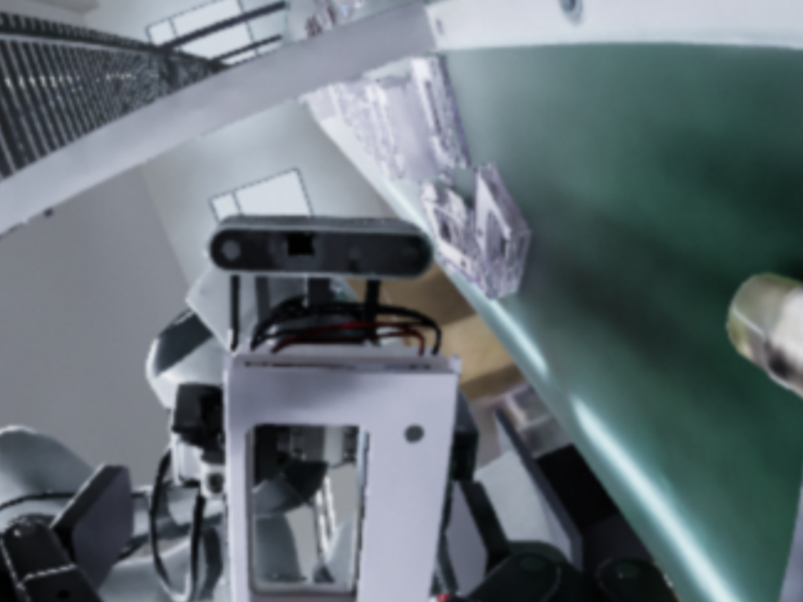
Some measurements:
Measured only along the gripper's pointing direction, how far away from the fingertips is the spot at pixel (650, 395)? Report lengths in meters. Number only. 0.118
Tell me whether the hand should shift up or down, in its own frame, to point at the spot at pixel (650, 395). down
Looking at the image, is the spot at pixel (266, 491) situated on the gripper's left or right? left
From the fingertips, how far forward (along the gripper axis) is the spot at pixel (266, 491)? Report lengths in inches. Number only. 10.0
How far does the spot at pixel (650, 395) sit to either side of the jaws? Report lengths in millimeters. right 180
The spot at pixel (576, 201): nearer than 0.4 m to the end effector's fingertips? yes
